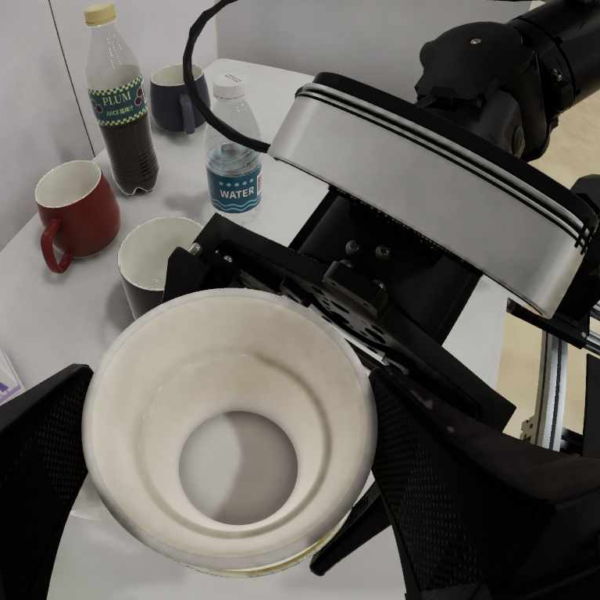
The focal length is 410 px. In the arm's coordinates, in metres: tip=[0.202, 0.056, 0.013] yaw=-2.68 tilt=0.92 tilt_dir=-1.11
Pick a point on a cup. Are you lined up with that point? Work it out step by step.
Cup: pixel (223, 424)
Spot straight below the gripper: (237, 449)
Error right in the image ≈ -0.006 m
Error up in the image ≈ 0.011 m
Image right, in the arm's axes = (cos(yaw), sin(yaw)) = (cos(-2.68), sin(-2.68)) = (-0.895, -0.445)
Image up, in the arm's axes = (-sin(yaw), cos(yaw)) = (0.445, -0.895)
Move = error right · image right + error up · image up = -0.006 · (-0.895, -0.445) + 0.011 · (0.445, -0.895) = (0.010, -0.007) m
Target = tip + move = (0.202, 0.056) + (0.010, -0.007) = (0.212, 0.049) m
Distance to move = √(0.010² + (-0.007)²) = 0.012 m
Lined up (within 0.02 m)? 0.012 < 0.02, so yes
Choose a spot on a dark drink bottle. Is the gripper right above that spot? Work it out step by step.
Dark drink bottle: pixel (124, 83)
Spot straight below the gripper: (237, 449)
Error right in the image ≈ -0.122 m
Error up in the image ≈ 0.349 m
Image right, in the arm's axes = (cos(yaw), sin(yaw)) = (cos(-2.68), sin(-2.68)) = (-0.895, -0.445)
Image up, in the arm's axes = (-sin(yaw), cos(yaw)) = (0.445, -0.895)
Move = error right · image right + error up · image up = -0.122 · (-0.895, -0.445) + 0.349 · (0.445, -0.895) = (0.264, -0.258) m
Target = tip + move = (0.202, 0.056) + (0.264, -0.258) = (0.466, -0.202) m
Distance to move = √(0.264² + (-0.258)²) = 0.369 m
Lined up (within 0.02 m)? 0.369 ≥ 0.02, so no
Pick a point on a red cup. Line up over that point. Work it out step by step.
Red cup: pixel (80, 232)
Spot straight below the gripper: (237, 449)
Error right in the image ≈ -0.175 m
Error up in the image ≈ 0.245 m
Image right, in the arm's axes = (cos(yaw), sin(yaw)) = (cos(-2.68), sin(-2.68)) = (-0.895, -0.445)
Image up, in the arm's axes = (-sin(yaw), cos(yaw)) = (0.445, -0.895)
Move = error right · image right + error up · image up = -0.175 · (-0.895, -0.445) + 0.245 · (0.445, -0.895) = (0.266, -0.141) m
Target = tip + move = (0.202, 0.056) + (0.266, -0.141) = (0.468, -0.085) m
Distance to move = √(0.266² + (-0.141)²) = 0.301 m
Lined up before moving (within 0.02 m)? 0.301 ≥ 0.02, so no
